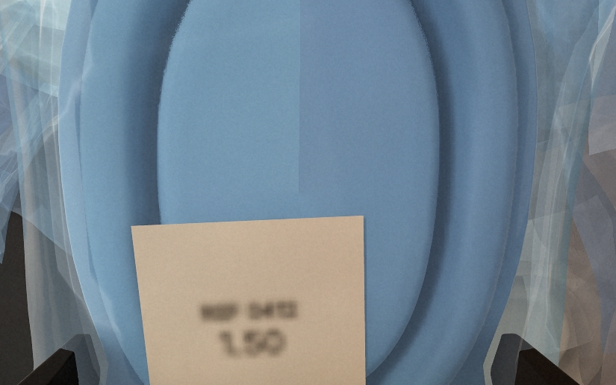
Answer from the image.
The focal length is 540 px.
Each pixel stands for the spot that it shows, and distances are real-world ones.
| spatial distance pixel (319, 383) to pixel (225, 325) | 2.3 cm |
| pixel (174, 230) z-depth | 10.2 cm |
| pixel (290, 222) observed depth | 10.3 cm |
